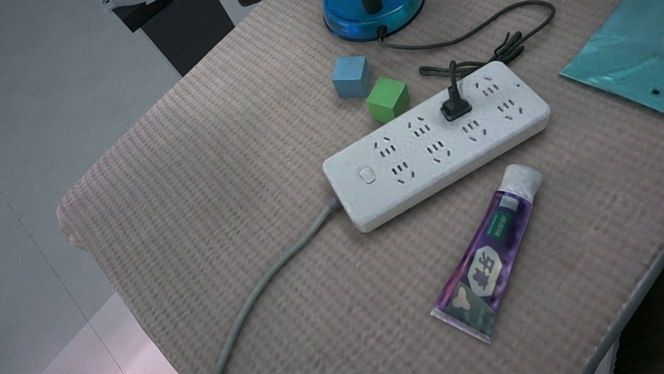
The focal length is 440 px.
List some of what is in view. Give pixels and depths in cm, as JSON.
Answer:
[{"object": "gray power strip cable", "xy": [271, 270], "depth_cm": 45.8}, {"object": "green block", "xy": [397, 100], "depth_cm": 48.0}, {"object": "white power strip", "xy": [399, 164], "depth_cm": 44.7}, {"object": "purple toothpaste tube", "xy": [477, 312], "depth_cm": 38.4}, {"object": "blue cube", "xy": [346, 72], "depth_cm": 51.8}, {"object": "black lamp power cord", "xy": [511, 48], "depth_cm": 49.5}]

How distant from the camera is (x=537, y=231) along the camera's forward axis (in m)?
0.409

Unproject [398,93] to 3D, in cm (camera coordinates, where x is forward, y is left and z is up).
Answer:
(48.3, -7.3, 10.2)

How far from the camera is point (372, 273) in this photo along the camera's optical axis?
1.425 ft

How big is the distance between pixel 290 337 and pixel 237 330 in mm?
57

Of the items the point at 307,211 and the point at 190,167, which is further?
the point at 190,167

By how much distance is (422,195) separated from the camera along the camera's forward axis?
440mm

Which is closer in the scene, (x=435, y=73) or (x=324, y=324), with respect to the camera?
(x=324, y=324)

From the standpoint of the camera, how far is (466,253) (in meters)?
0.402

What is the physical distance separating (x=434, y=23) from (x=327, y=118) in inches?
7.28

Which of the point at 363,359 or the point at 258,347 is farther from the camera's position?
the point at 258,347

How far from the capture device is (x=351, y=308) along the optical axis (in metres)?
0.424

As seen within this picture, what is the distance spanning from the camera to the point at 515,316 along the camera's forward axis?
15.02 inches

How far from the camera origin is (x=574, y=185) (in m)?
0.419

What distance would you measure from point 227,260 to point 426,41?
1.178 feet

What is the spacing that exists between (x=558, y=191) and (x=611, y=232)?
2.21 inches

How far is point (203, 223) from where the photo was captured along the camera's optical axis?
519 mm

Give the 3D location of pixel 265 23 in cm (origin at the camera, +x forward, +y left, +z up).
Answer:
(65.4, 9.9, 24.3)
